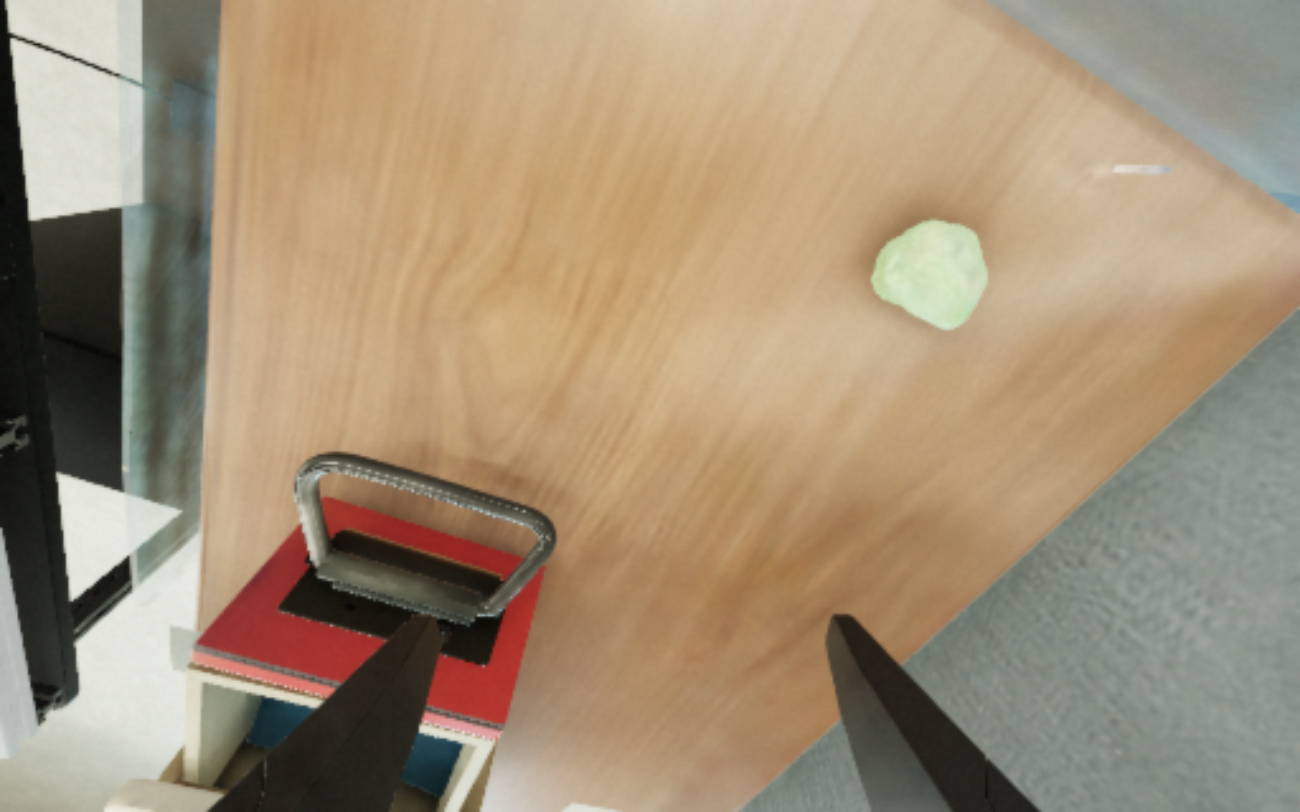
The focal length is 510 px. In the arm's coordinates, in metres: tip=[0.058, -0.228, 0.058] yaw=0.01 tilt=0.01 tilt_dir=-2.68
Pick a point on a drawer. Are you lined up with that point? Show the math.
Drawer: pixel (344, 592)
Spot straight below the gripper: (643, 384)
Error right in the image ≈ -0.125 m
Error up in the image ≈ -0.073 m
Image right, in the arm's axes = (cos(yaw), sin(yaw)) = (cos(0.01), sin(0.01)) = (1.000, 0.010)
Image up, in the arm's axes = (-sin(yaw), cos(yaw)) = (-0.010, 1.000)
Move = error right * image right + error up * image up = -0.125 * (1.000, 0.010) + (-0.073) * (-0.010, 1.000) = (-0.124, -0.074) m
New position = tip + move = (0.058, -0.228) + (-0.124, -0.074) = (-0.066, -0.302) m
Length of the move = sqrt((-0.124)^2 + (-0.074)^2) = 0.144 m
Lined up (within 0.02 m)? 0.144 >= 0.02, so no
